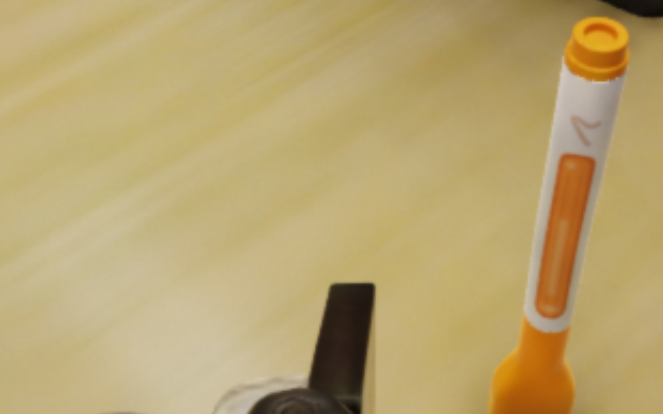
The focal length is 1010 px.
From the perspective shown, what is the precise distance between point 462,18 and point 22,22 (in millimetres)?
154

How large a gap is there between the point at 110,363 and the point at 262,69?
0.382 feet

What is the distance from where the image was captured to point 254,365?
0.863ft

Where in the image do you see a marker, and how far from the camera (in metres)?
(599, 54), 0.154 metres

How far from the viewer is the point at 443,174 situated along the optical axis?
0.994 feet

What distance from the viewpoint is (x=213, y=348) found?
267 mm

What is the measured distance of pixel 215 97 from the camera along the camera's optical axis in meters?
0.329

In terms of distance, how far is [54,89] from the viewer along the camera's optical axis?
33.4 centimetres

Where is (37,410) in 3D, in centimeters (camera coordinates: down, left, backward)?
(5.0, 7.2, -25.7)

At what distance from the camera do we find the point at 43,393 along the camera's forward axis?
0.854 ft

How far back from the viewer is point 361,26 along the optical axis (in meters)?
0.350

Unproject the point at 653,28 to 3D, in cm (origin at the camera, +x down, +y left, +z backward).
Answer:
(-6.2, -11.2, -34.4)

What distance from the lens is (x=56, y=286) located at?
0.925 ft
